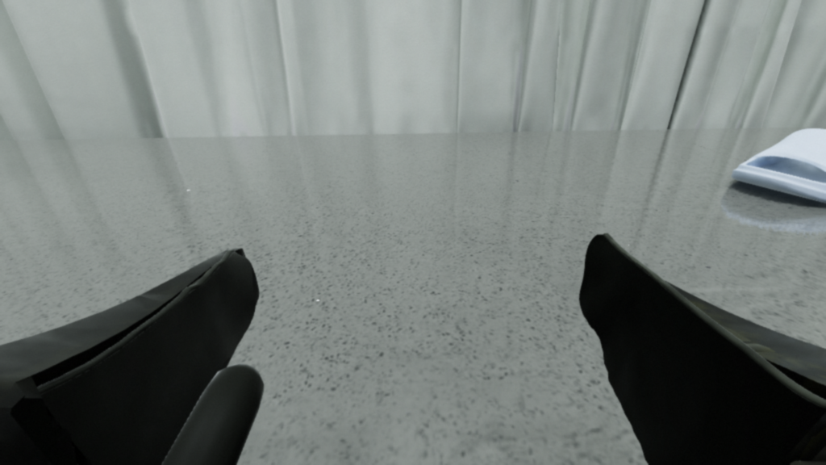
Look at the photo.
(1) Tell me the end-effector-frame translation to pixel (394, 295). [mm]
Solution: left by 17 millimeters, then down by 99 millimeters, then forward by 107 millimeters
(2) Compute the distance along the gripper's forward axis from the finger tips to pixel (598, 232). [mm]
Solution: 196 millimeters
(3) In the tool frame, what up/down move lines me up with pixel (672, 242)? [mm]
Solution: down by 97 millimeters
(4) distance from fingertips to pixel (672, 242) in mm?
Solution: 297 millimeters
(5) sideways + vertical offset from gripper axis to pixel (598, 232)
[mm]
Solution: right by 164 millimeters, then down by 99 millimeters
